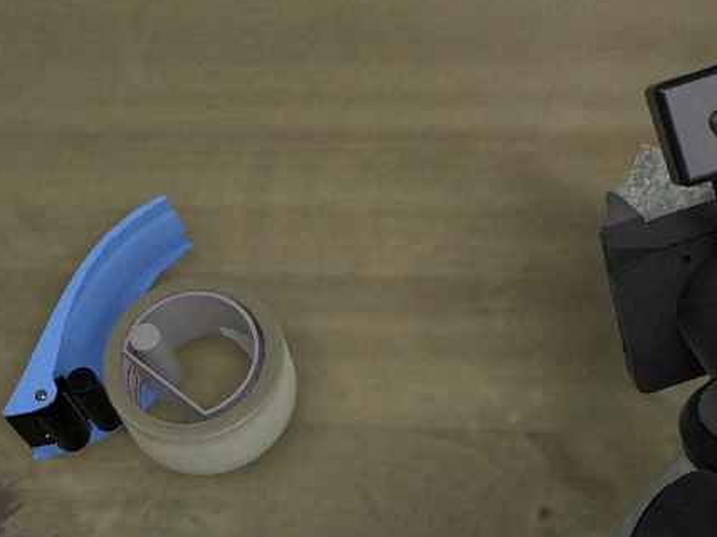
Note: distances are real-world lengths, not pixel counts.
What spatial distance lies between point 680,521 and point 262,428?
34.2 cm

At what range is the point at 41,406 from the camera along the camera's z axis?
0.834m

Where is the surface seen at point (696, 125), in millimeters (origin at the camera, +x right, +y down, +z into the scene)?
(129, -55, 617)

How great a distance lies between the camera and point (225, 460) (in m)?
0.847

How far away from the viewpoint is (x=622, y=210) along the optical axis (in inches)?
27.81

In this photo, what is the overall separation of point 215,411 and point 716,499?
34.2cm

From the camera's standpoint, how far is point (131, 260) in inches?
35.53

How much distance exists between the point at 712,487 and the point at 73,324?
42.9 cm

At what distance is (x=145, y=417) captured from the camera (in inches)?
32.58

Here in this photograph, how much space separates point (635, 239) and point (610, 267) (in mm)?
19

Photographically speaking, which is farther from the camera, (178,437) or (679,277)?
(178,437)

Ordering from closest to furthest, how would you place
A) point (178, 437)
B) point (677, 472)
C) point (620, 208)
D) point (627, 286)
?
1. point (677, 472)
2. point (627, 286)
3. point (620, 208)
4. point (178, 437)

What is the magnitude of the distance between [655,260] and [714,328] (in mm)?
39

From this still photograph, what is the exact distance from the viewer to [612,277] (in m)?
0.664

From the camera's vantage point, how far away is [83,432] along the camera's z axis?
86.8 cm

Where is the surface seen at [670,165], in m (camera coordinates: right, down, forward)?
(0.121, -0.040, 0.629)

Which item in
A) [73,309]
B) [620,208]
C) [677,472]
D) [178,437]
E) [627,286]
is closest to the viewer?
[677,472]

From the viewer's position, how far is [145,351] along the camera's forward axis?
0.844 m

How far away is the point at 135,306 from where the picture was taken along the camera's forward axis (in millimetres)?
858

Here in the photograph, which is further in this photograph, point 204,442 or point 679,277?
point 204,442

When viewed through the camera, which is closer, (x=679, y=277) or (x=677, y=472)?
(x=677, y=472)

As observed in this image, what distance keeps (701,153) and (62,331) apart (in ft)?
1.234

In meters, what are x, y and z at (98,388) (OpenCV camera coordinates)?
(-0.133, 0.061, 0.842)
